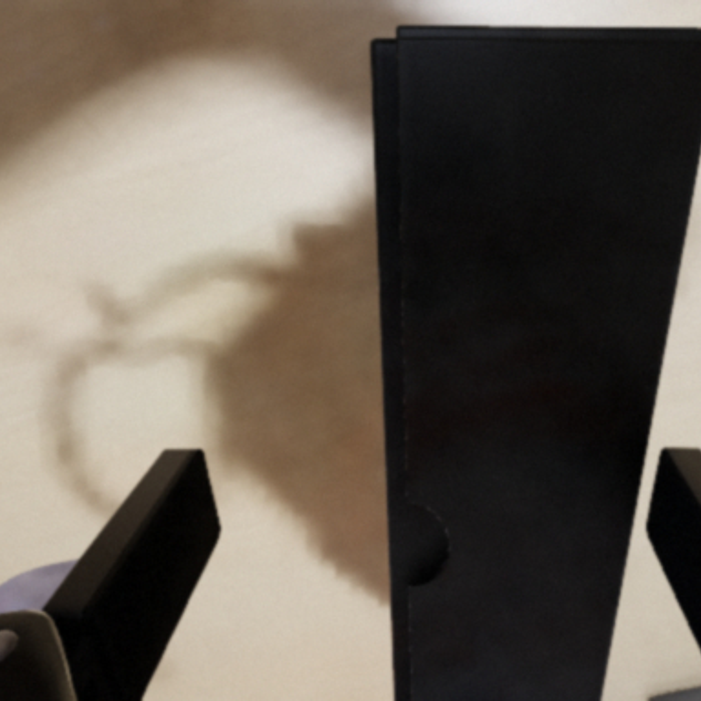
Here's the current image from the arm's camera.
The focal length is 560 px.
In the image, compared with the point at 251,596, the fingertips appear higher.
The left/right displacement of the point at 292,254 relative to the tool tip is 0.062 m to the left.
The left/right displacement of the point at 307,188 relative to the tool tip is 0.053 m to the left.
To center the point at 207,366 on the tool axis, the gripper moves 0.109 m to the left and 0.048 m down.
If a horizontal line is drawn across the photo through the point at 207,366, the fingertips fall below it.
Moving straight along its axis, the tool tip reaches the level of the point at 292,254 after 0.137 m.
